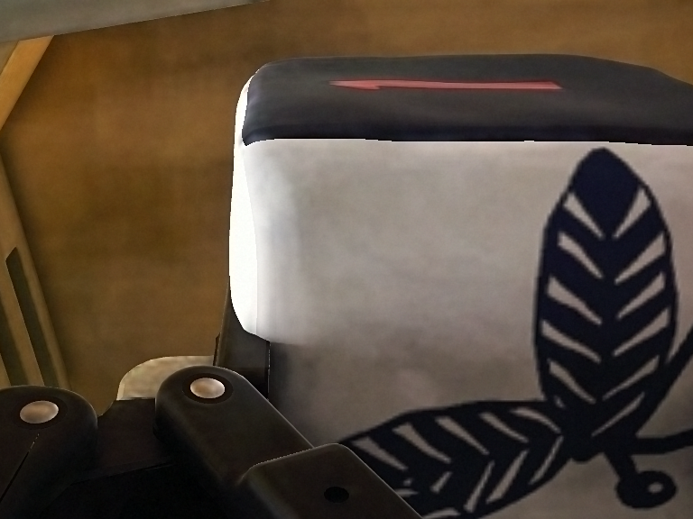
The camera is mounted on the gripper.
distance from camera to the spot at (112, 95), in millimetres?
approx. 252 millimetres

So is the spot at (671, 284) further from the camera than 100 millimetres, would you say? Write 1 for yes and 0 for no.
1

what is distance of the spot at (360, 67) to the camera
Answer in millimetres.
approx. 183 millimetres

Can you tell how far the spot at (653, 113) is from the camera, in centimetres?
approx. 14.1 centimetres

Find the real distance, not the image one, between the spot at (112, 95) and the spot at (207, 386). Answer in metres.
approx. 0.154 metres

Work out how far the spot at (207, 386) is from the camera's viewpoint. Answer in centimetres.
approx. 11.6 centimetres

